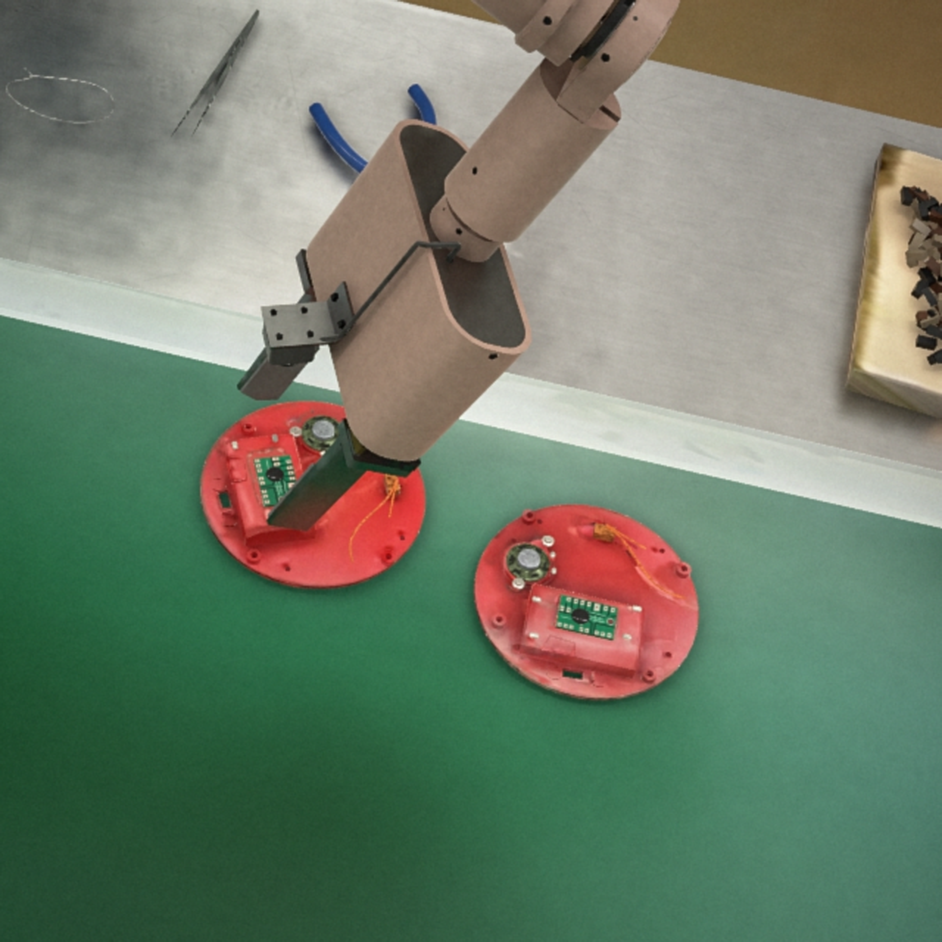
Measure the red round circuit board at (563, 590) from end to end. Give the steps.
Physical size ≈ 12.7 cm
Edge pixels: (484, 551), (688, 653)
Size in pixels = √((688 − 484)² + (653 − 551)²) = 228 px
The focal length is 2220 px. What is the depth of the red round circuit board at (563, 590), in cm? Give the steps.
Depth = focal length × physical size / size in pixels = 2220 × 12.7 / 228 = 123.7 cm
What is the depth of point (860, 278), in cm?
141.5
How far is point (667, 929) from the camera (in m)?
1.140
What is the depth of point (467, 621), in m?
1.229
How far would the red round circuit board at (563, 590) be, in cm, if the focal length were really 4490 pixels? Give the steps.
Depth = focal length × physical size / size in pixels = 4490 × 12.7 / 228 = 250.1 cm
